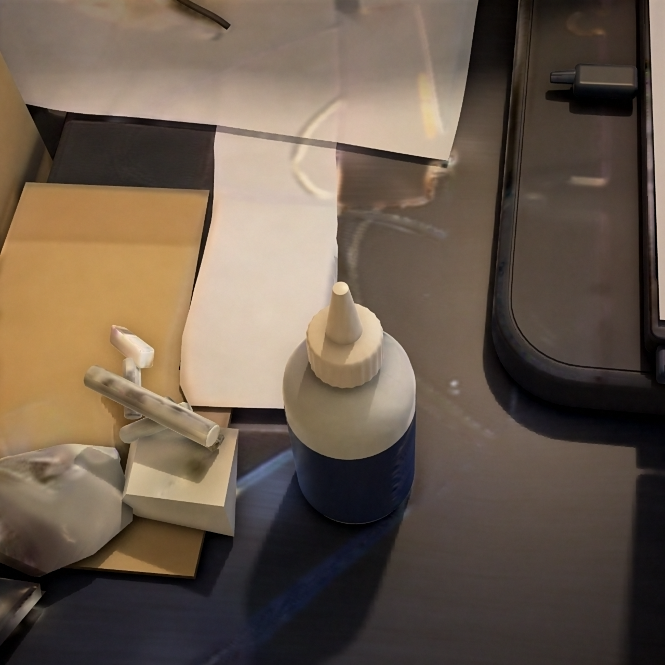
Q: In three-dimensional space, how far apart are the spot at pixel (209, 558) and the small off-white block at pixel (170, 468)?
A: That's roughly 3.4 centimetres.
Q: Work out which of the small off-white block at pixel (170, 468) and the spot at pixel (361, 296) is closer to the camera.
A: The small off-white block at pixel (170, 468), it seems.
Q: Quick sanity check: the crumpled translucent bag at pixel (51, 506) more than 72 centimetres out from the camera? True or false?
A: False
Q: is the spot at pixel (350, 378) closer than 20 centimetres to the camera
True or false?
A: False
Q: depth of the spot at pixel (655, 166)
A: The camera is 39.7 centimetres from the spot at pixel (655, 166).
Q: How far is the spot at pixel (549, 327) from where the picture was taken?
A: I'd say 38.3 centimetres.
